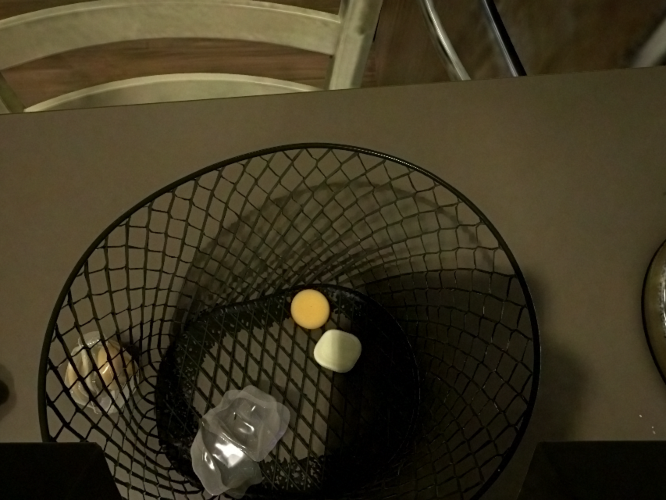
[INFO] depth of the black mesh basket located at column 199, row 328: 30.9 cm
[INFO] the empty wrapper located at column 232, row 440 vs pixel column 507, row 11 nearer: the empty wrapper located at column 232, row 440
[INFO] the pale rounded-square candy located at column 339, row 344 depth value: 30.4 cm
